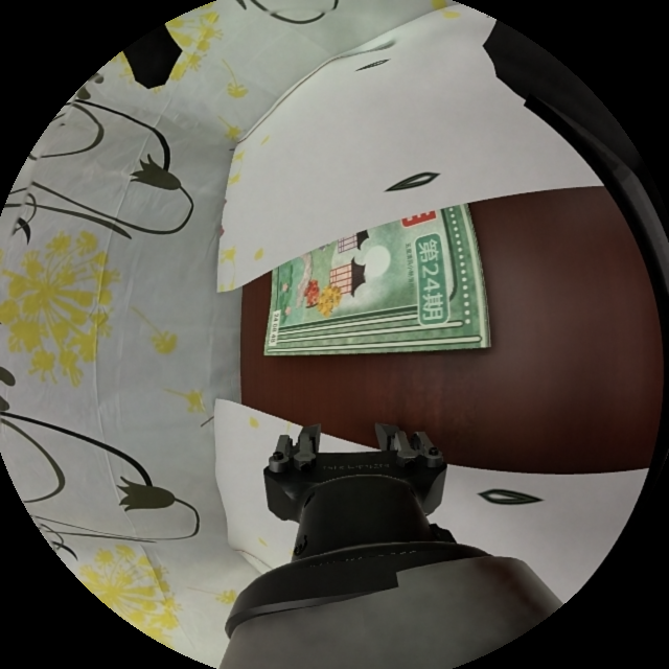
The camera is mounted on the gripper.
What's the camera's distance to pixel column 387, row 151?
Answer:
188 mm.
What's the depth to pixel column 110, row 284?
Answer:
275 mm.
Pixel column 110, row 284 to pixel column 491, row 130, how far?
Answer:
528 mm.
in the picture how much farther away pixel column 204, row 182 is than pixel column 511, row 476
Answer:
264 mm.
In three-dimensional space, how far apart are pixel column 387, row 151 and pixel column 198, row 386?
Answer:
449 mm.
depth of pixel column 198, row 386 relative to pixel column 491, row 130, how much more
Answer:
265 mm.
